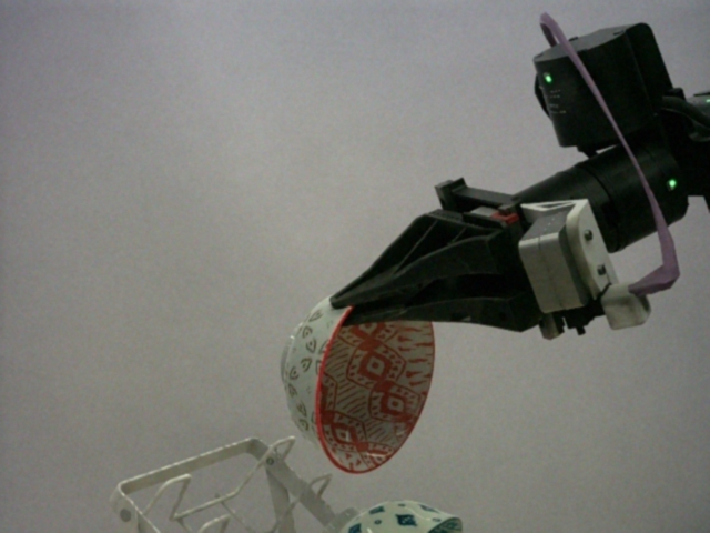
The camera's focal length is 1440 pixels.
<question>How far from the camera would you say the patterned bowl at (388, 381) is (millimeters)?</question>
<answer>I'd say 921 millimetres.</answer>
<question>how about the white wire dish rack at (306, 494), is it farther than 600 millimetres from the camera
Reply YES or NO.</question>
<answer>YES.</answer>
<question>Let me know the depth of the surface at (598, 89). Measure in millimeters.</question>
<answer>Roughly 810 millimetres.</answer>
